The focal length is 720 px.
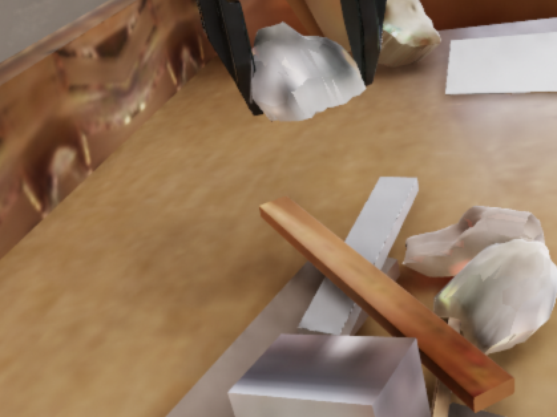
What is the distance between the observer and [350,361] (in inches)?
8.81

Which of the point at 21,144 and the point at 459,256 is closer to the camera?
the point at 459,256

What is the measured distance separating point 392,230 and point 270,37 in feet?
0.340

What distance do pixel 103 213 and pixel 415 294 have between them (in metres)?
0.221

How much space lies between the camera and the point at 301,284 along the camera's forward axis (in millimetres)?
324

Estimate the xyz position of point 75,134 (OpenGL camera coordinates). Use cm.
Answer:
(-14.0, 5.1, -50.0)

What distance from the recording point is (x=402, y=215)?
0.351 metres

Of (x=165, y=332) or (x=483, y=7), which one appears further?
(x=483, y=7)

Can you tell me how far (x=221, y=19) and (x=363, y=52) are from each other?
2.52 inches

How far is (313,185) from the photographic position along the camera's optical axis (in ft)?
1.415

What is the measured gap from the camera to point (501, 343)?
0.265 meters

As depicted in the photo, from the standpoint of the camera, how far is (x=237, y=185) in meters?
0.452

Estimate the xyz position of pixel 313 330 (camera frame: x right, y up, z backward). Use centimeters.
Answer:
(1.3, -4.8, -28.2)

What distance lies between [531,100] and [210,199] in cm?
21.8

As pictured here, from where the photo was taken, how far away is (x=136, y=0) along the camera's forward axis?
58.1cm

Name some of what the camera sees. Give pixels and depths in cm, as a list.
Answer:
- flat white sheet (549, 73): 50.1 cm
- long grey bar (386, 227): 33.8 cm

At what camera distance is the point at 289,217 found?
1.135 ft
